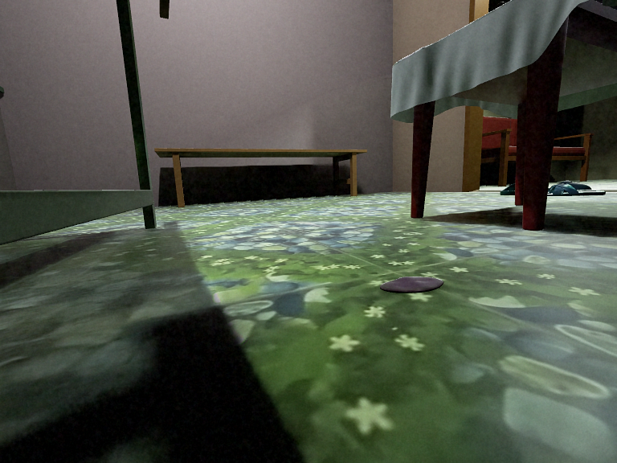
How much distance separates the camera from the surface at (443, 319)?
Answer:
24.1 cm
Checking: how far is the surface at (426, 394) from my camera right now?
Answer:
15.8 cm
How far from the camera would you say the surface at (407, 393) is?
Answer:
15.9 cm
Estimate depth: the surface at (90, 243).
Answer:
70.9 cm
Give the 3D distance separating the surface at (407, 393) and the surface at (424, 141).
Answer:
83.1 cm
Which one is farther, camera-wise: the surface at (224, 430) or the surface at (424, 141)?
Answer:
The surface at (424, 141)
